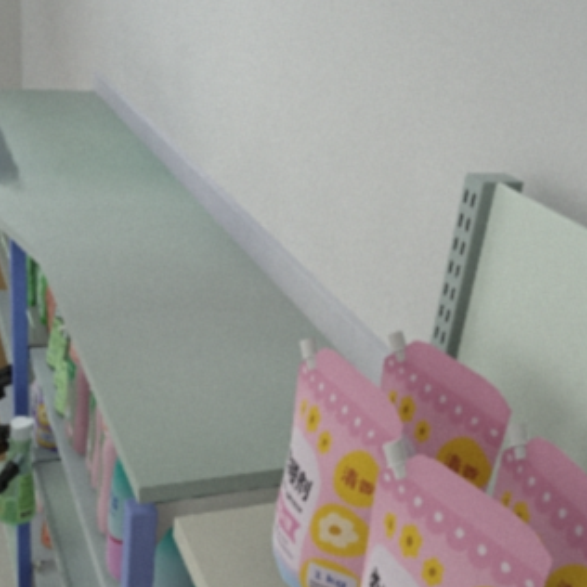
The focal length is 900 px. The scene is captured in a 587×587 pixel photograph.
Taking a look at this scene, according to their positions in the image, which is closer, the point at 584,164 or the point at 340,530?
the point at 340,530

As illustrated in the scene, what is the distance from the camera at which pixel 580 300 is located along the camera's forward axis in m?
0.799

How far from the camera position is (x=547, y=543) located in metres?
0.695

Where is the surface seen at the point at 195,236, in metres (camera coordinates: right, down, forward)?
(-0.184, -0.105, 1.675)

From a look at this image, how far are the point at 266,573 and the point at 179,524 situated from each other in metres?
0.112

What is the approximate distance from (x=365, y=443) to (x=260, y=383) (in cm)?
43.7

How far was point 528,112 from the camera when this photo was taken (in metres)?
0.944

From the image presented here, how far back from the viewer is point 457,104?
105.6 centimetres

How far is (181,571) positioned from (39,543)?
1222mm

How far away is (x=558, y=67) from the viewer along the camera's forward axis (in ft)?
2.956

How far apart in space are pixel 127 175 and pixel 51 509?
0.749m

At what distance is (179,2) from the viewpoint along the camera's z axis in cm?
199.3

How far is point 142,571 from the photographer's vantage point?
97.7cm

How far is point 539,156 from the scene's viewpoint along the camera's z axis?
93.1cm

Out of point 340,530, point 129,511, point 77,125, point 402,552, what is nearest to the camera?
point 402,552

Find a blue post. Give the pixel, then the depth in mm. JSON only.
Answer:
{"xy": [19, 391], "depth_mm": 1931}

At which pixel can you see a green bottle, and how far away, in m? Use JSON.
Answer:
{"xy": [6, 511], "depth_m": 1.788}

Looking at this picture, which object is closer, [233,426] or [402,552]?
[402,552]

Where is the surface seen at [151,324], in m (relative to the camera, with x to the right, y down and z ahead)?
(-0.211, 0.046, 1.317)
